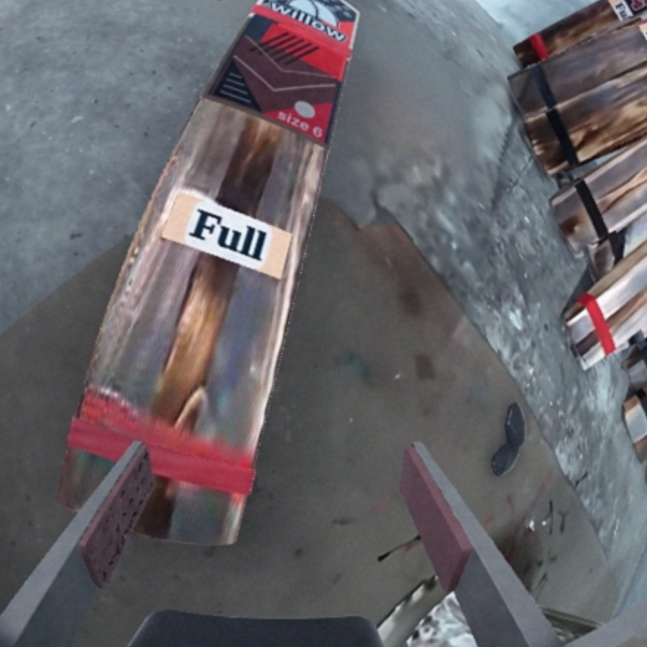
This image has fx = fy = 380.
Tell me how far the end effector's fingertips are from the spot at pixel column 202, row 506. Reply in plain English.
Answer: The distance separating the spot at pixel column 202, row 506 from the fingertips is 105 mm.
How far forward must the end effector still travel before its fingertips draw even with the cricket bat @ column 203, row 241? Reply in plain English.
Answer: The forward offset of the cricket bat @ column 203, row 241 from the gripper's fingertips along the tool axis is 121 mm.
The gripper tips — how far from the spot at pixel column 206, row 255? Reply in plain English.
Answer: Distance from the claw tips to the spot at pixel column 206, row 255 is estimated at 146 mm.
How far to go forward till I'm level with the spot at pixel column 188, row 158? Reply in plain English.
Answer: Along the tool axis, the spot at pixel column 188, row 158 sits beyond the tool tip by 141 mm.
Give the lateral move that would center the gripper on the cricket bat @ column 203, row 241. Reply in plain English.
Answer: Centering the tool tip on the cricket bat @ column 203, row 241 calls for a sideways translation of 48 mm to the left.
alignment move for the spot at pixel column 188, row 158? Reply in plain English.
Answer: To point right at the spot at pixel column 188, row 158, I need to shift 63 mm to the left and 139 mm up.
Is moving up or moving down in the wrist cam view what aims the gripper at the cricket bat @ column 203, row 241? Reply in plain English.
Answer: To point straight at the cricket bat @ column 203, row 241, the robot's hand shifts in its camera picture up.
